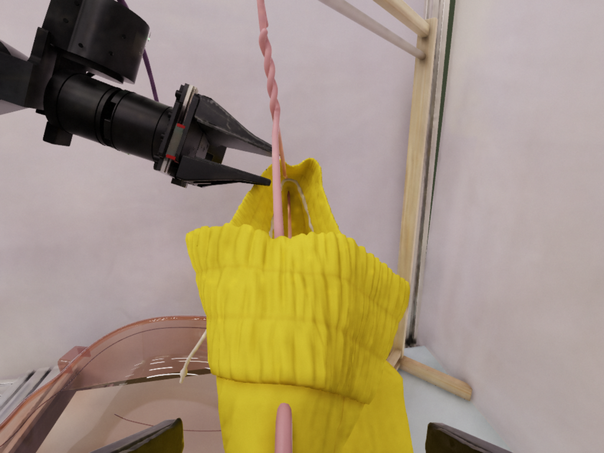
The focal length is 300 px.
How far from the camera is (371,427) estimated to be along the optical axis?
0.243m

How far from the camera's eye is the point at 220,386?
0.091 meters

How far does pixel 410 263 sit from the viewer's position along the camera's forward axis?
0.537 meters

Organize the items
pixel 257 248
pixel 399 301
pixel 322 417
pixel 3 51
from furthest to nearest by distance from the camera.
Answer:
1. pixel 3 51
2. pixel 399 301
3. pixel 257 248
4. pixel 322 417

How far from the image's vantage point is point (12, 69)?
23.4 centimetres

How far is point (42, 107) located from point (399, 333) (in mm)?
616

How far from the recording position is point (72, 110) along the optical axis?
0.265m

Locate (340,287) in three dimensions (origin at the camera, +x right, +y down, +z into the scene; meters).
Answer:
(0.013, 0.021, 0.102)

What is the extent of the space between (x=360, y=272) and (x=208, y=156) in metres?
0.338

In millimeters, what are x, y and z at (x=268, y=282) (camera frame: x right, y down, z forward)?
(-11, 19, 100)

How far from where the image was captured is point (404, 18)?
1.196ft

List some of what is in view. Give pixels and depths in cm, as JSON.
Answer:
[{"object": "pink hanger", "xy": [267, 55], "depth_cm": 18.1}, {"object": "wooden clothes rack", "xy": [429, 40], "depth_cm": 43.4}]

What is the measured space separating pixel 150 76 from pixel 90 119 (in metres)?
0.131

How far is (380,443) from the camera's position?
0.242 m

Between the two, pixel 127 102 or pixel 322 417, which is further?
pixel 127 102

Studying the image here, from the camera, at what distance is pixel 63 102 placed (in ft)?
0.861

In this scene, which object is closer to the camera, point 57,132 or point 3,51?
point 3,51

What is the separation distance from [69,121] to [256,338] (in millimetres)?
295
